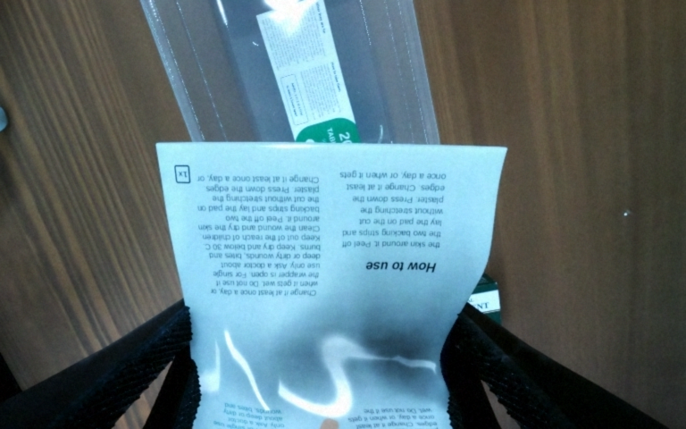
So how far away from us is point <239, 189> in this picture?
A. 4.2 centimetres
B. 6.9 centimetres
C. 11.5 centimetres
D. 19.1 centimetres
Answer: B. 6.9 centimetres
Depth to the white box at <309, 57>, please.
A. 44.8 centimetres
B. 22.6 centimetres
Answer: B. 22.6 centimetres
How much distance separates the camera from point <366, 332>?
A. 7.7 centimetres
B. 3.8 centimetres
Answer: A. 7.7 centimetres
Taking depth into account, what's the distance between point <63, 343> and the white box at <309, 57>?
A. 170.3 centimetres
B. 79.3 centimetres
C. 36.9 centimetres
Answer: C. 36.9 centimetres
In this picture, how far from the camera is point <636, 37>?
A. 11.8 centimetres
B. 24.5 centimetres
Answer: B. 24.5 centimetres
